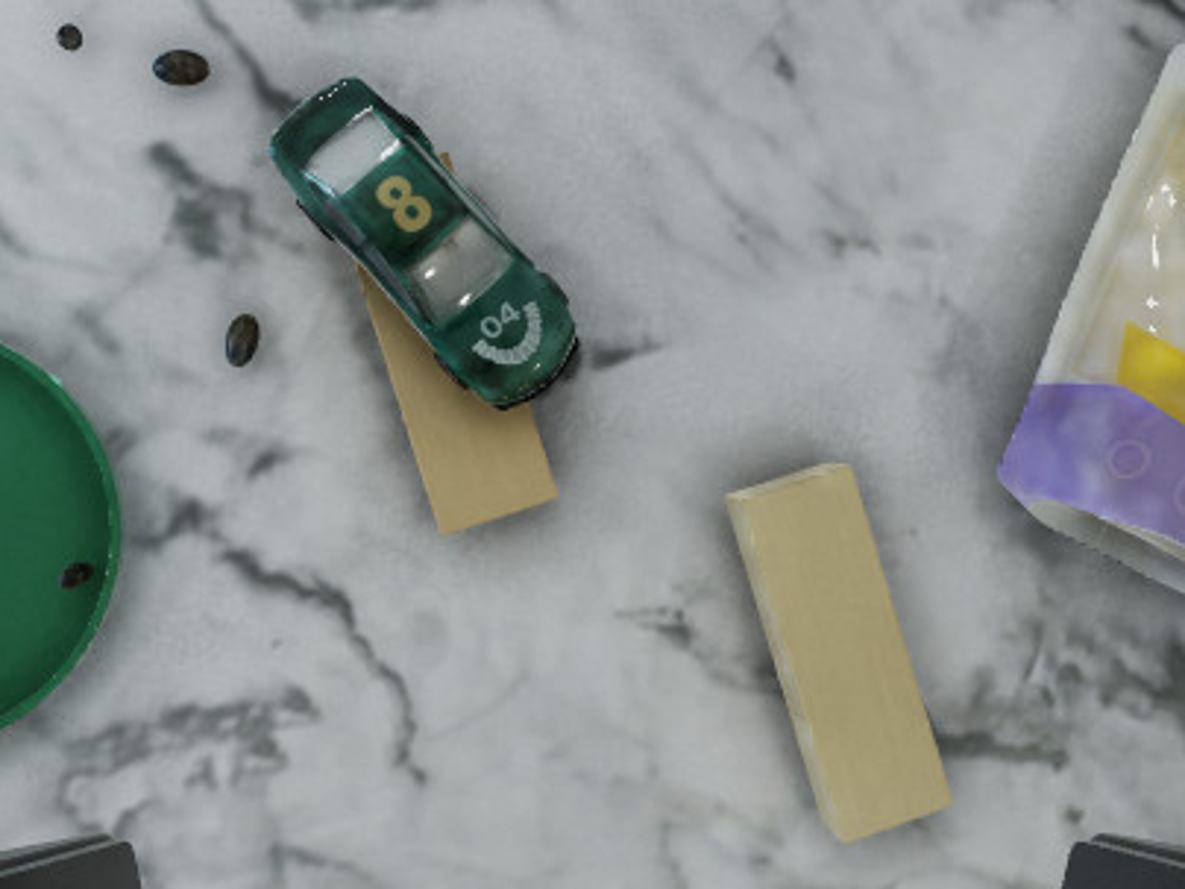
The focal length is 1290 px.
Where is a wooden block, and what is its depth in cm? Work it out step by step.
Position in the image: (811, 514)
Endpoints: (785, 475), (892, 826)
Apparent size = sqrt((892 - 785)**2 + (826 - 475)**2) = 367 px
True size ~ 7.6 cm
Distance = focal length * true size / apparent size = 1290 * 7.6 / 367 = 26.7 cm
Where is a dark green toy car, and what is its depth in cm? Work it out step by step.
Position in the image: (470, 283)
Endpoints: (301, 103), (551, 384)
Apparent size = sqrt((551 - 301)**2 + (384 - 103)**2) = 376 px
True size ~ 7.3 cm
Distance = focal length * true size / apparent size = 1290 * 7.3 / 376 = 25.0 cm
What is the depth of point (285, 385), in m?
0.271
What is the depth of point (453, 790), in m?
0.271
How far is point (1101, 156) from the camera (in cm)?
29.7
